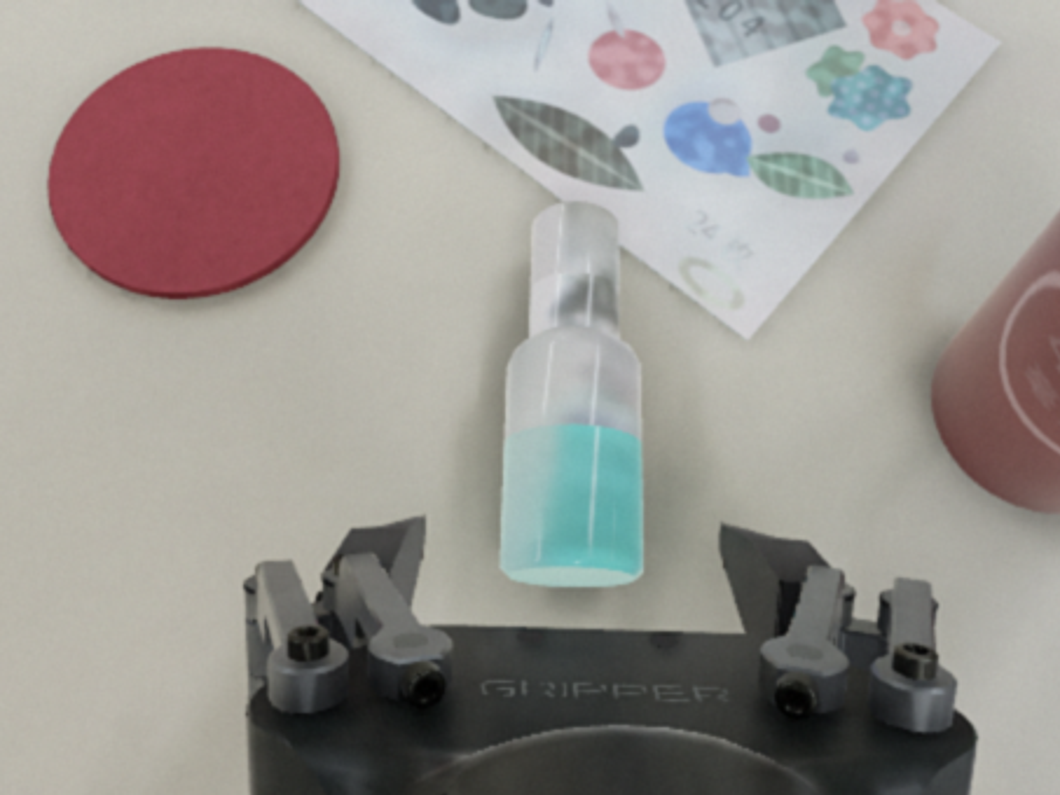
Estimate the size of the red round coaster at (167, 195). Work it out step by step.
Actual size ≈ 9.1 cm
Edge pixels: (63, 238), (325, 108)
Size in the image = √((325 − 63)² + (238 − 108)²) = 292 px
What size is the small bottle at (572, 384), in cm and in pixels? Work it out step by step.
Actual size ≈ 8.2 cm
Edge pixels: (572, 274), (572, 586)
Size in the image = 586 − 274 = 312 px
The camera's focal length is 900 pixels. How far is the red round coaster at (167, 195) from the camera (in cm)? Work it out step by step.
Distance from the camera = focal length × actual size / size in the image = 900 × 9.1 / 292 = 28.0 cm
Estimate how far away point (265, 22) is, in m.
0.308
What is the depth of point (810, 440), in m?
0.259
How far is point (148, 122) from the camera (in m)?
0.290
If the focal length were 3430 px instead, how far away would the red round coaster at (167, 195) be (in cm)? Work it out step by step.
Distance from the camera = focal length × actual size / size in the image = 3430 × 9.1 / 292 = 106.9 cm
